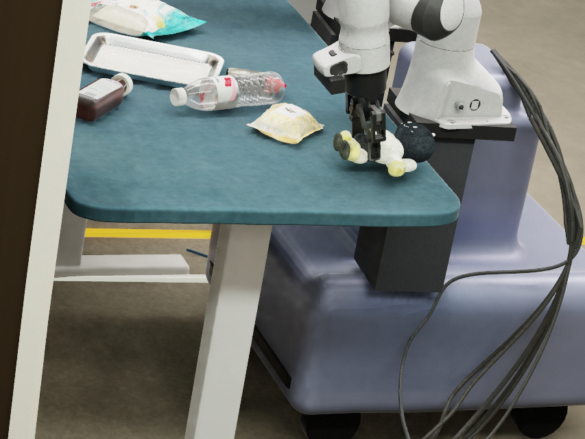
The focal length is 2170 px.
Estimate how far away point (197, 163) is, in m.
3.745
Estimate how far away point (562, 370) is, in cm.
445.6
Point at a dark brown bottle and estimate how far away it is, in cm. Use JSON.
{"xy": [106, 94], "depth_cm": 384.5}
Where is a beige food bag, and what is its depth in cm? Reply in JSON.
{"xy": [291, 125], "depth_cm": 389.7}
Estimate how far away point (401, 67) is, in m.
4.428
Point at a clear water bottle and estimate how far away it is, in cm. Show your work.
Position in the image: (207, 93)
Edge pixels: (232, 75), (235, 106)
Span in pixels = sqrt((235 - 232)^2 + (106 - 75)^2) = 31 px
Physical span: about 5.8 cm
Depth = focal length * physical span / span in pixels = 2170 * 5.8 / 31 = 406.0 cm
